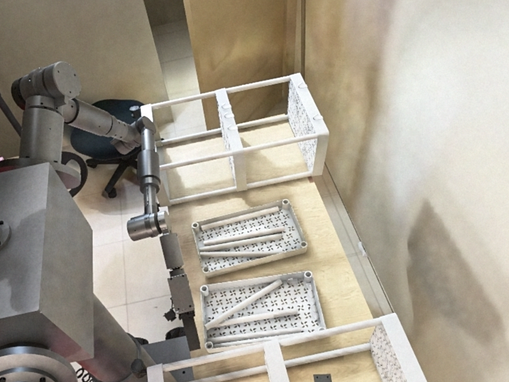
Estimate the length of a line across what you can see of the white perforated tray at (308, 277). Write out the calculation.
Actual size ≈ 34.1 cm
Edge pixels: (202, 319), (319, 303)
Size in pixels = sqrt((319 - 202)^2 + (319 - 303)^2) = 118 px
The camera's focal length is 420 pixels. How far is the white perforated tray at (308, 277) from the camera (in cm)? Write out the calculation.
Depth = focal length * actual size / size in pixels = 420 * 34.1 / 118 = 121.4 cm
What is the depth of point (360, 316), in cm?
116.6
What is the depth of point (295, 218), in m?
1.342
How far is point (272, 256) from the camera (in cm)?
127.6
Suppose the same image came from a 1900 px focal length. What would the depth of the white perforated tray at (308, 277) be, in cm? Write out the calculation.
Depth = focal length * actual size / size in pixels = 1900 * 34.1 / 118 = 549.1 cm
